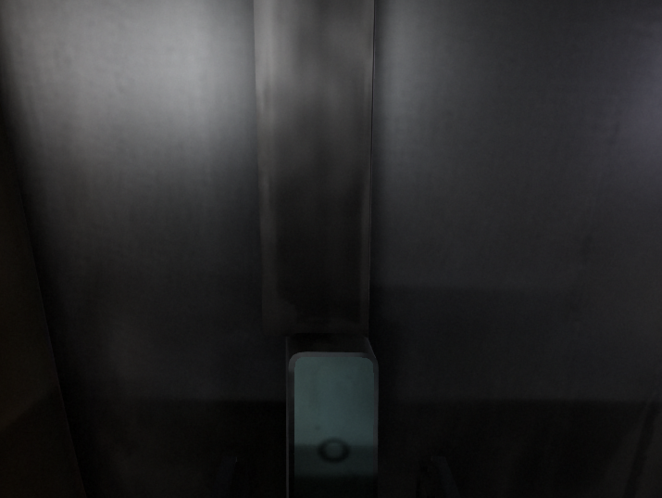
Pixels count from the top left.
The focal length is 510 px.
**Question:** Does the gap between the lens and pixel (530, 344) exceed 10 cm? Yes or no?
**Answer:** Yes

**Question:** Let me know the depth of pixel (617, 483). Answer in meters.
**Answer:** Approx. 0.160 m

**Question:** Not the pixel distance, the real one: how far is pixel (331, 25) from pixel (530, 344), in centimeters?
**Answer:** Approx. 9.9 cm

